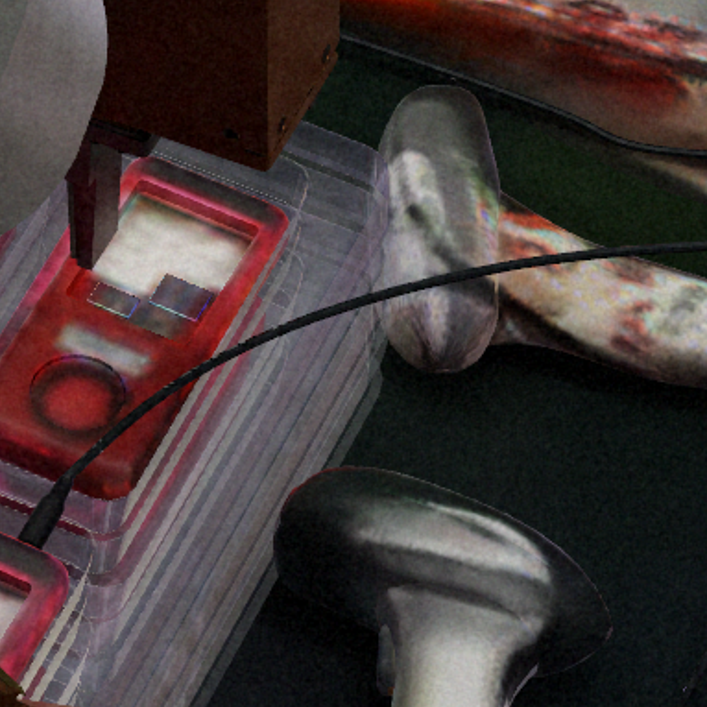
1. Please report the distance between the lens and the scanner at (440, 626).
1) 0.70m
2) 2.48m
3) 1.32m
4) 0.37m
3)
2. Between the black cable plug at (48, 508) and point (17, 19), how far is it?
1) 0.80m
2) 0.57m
1)
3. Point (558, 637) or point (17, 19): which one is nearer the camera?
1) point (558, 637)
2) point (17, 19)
2)
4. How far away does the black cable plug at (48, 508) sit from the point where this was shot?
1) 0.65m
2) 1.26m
2)
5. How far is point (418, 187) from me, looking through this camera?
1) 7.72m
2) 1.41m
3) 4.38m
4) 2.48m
2)
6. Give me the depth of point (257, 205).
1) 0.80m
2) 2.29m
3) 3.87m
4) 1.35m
4)
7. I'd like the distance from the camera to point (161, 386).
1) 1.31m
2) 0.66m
1)
